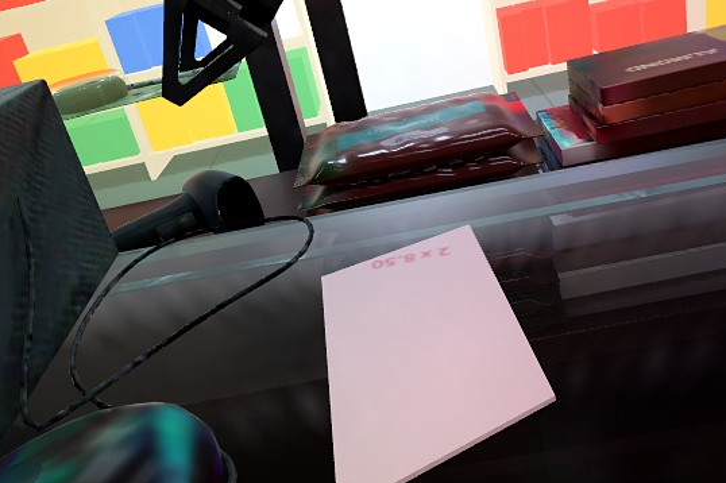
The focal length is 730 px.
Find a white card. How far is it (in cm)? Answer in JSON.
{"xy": [397, 351], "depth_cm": 26.4}
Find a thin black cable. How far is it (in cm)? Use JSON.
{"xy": [109, 381], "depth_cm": 28.2}
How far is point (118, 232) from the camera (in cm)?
63.6
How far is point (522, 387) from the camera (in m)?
0.232
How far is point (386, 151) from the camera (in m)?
0.387
